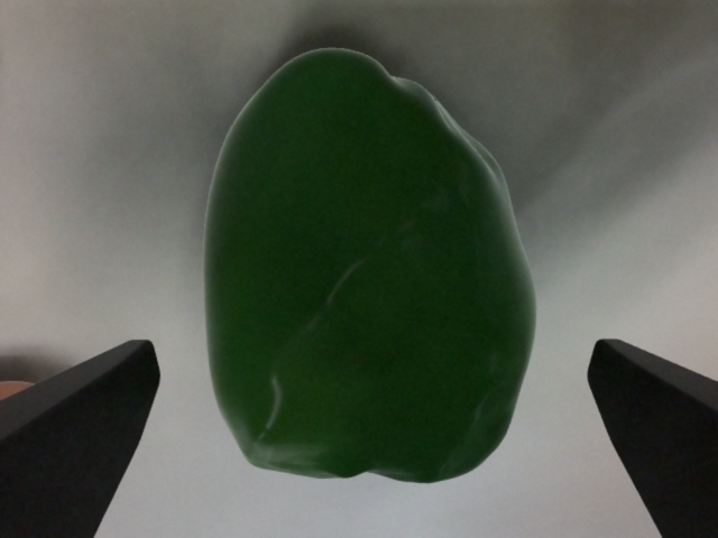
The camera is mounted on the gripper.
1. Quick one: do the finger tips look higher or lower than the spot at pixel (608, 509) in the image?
The finger tips are higher in the image.
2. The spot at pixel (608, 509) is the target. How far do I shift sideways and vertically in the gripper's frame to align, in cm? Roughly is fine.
Move 15 cm to the right and 22 cm down.
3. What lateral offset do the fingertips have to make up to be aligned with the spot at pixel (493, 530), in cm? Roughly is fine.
Looks like 8 cm to the right.
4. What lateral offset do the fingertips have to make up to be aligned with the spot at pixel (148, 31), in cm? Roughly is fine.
Looks like 5 cm to the left.
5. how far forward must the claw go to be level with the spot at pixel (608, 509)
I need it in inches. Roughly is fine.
About 5 in along the axis.
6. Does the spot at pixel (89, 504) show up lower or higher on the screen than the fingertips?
In the picture, the spot at pixel (89, 504) appears lower than the fingertips.
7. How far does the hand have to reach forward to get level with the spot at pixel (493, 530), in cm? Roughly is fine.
Still 11 cm.
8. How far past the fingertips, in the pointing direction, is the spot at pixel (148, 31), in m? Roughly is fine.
0.05 m along the approach axis.
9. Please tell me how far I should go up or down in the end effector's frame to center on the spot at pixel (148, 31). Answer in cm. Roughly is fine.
You'd move 5 cm up.
